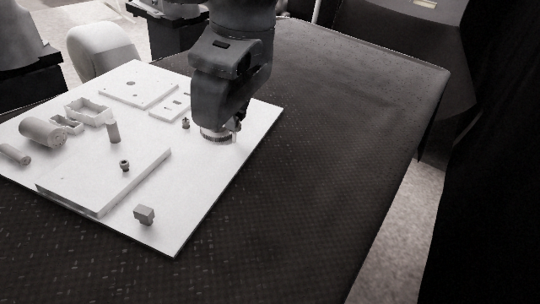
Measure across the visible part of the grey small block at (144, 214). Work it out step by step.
Physical size ~ 2.6 cm
Edges: (132, 210), (153, 218)
Size in the image = sqrt((153 - 132)**2 + (218 - 210)**2) = 22 px
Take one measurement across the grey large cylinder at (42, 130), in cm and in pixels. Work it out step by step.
Physical size ~ 3.4 cm
Edges: (38, 142), (47, 121)
Size in the image = sqrt((47 - 38)**2 + (142 - 121)**2) = 23 px
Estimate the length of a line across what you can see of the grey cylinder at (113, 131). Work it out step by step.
Physical size ~ 3.9 cm
Edges: (110, 119), (116, 143)
Size in the image = sqrt((116 - 110)**2 + (143 - 119)**2) = 25 px
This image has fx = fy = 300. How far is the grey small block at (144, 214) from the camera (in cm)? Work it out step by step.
Depth = focal length * physical size / size in the image = 300 * 2.6 / 22 = 35.5 cm
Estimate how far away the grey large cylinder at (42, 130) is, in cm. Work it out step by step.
Depth = focal length * physical size / size in the image = 300 * 3.4 / 23 = 44.3 cm
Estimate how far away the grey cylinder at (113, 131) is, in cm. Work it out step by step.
Depth = focal length * physical size / size in the image = 300 * 3.9 / 25 = 46.8 cm
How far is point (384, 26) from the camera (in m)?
1.61
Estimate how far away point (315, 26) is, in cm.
109.5
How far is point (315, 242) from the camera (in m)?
0.41
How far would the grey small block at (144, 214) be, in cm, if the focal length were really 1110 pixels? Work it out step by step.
Depth = focal length * physical size / size in the image = 1110 * 2.6 / 22 = 131.2 cm
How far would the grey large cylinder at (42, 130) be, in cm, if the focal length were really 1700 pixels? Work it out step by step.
Depth = focal length * physical size / size in the image = 1700 * 3.4 / 23 = 251.3 cm
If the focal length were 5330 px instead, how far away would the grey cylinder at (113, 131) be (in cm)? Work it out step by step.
Depth = focal length * physical size / size in the image = 5330 * 3.9 / 25 = 831.5 cm
